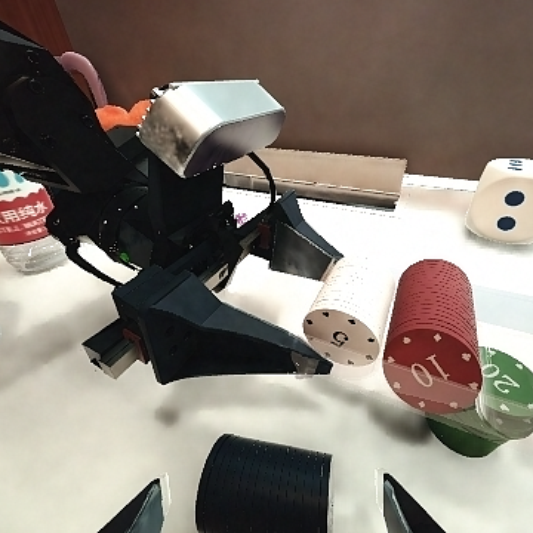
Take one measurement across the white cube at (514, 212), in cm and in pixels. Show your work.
True size ≈ 10.6 cm
Opposite edges: (505, 242), (532, 159)
Size in pixels = √((532 − 505)² + (242 − 159)²) = 87 px
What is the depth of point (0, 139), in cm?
12.9
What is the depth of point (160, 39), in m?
0.551
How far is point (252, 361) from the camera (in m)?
0.146
